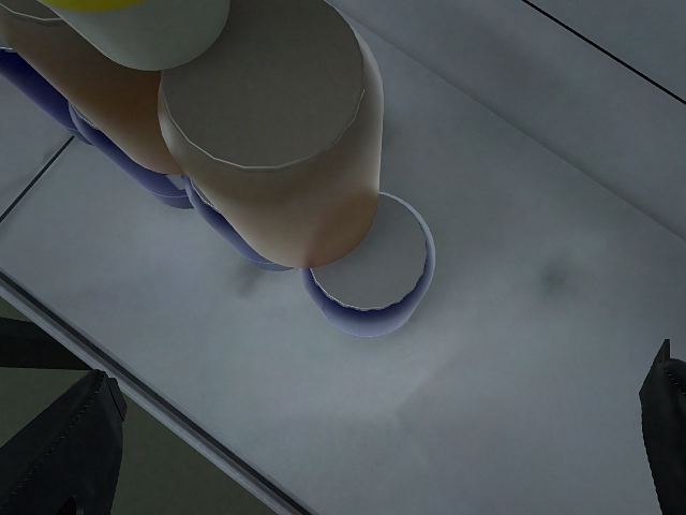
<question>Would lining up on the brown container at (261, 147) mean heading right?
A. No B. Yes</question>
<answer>A</answer>
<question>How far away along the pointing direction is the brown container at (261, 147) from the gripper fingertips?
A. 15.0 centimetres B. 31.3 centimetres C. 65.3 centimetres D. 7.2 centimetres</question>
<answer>D</answer>
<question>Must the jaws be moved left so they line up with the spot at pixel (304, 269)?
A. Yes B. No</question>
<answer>A</answer>
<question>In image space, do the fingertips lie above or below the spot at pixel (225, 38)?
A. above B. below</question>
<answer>B</answer>
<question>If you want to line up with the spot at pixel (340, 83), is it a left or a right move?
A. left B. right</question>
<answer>A</answer>
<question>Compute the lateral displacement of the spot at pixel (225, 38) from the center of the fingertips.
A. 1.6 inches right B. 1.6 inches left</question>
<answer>B</answer>
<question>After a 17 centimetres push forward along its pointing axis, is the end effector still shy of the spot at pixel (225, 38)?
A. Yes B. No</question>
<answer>B</answer>
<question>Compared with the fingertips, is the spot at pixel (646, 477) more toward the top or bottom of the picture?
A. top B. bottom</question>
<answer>B</answer>
